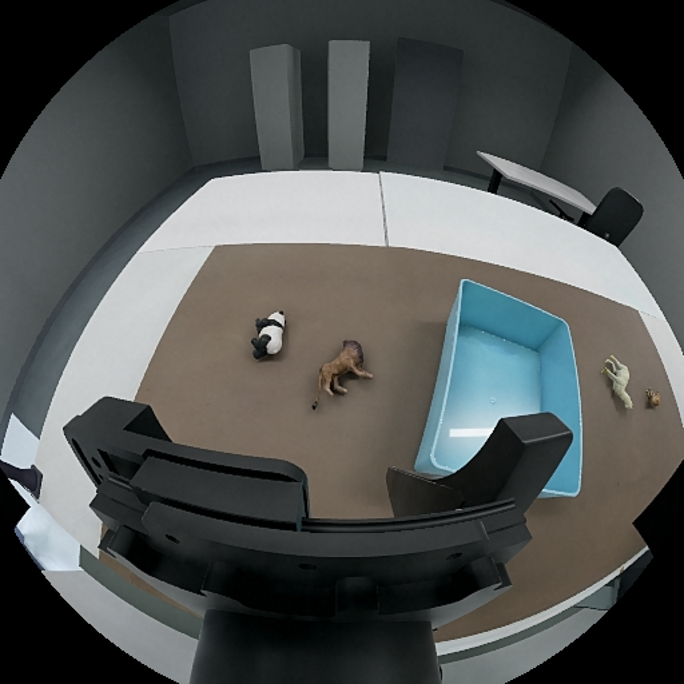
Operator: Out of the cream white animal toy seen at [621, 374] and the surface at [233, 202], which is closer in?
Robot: cream white animal toy seen at [621, 374]
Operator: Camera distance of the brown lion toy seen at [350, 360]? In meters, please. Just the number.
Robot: 0.400
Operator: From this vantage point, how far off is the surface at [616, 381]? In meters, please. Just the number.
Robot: 0.379
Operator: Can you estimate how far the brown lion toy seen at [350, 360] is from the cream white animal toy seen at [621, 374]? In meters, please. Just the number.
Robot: 0.680
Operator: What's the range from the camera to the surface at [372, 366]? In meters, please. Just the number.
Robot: 0.434
